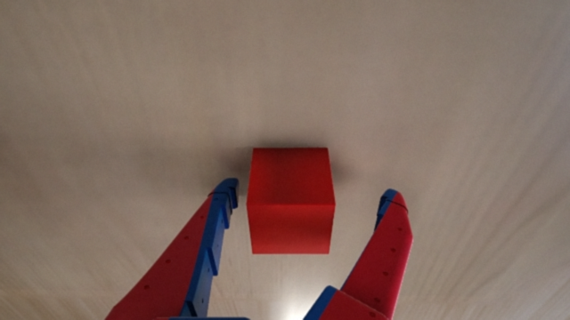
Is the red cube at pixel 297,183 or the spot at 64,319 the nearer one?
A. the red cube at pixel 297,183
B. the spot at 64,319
A

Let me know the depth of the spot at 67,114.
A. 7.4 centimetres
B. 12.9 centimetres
B

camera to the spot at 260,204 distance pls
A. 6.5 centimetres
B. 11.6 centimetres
B

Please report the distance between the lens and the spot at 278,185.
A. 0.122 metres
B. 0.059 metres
A

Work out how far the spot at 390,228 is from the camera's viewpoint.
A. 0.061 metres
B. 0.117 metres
B

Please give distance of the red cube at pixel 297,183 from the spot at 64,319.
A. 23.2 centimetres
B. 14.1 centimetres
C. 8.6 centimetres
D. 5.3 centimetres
A

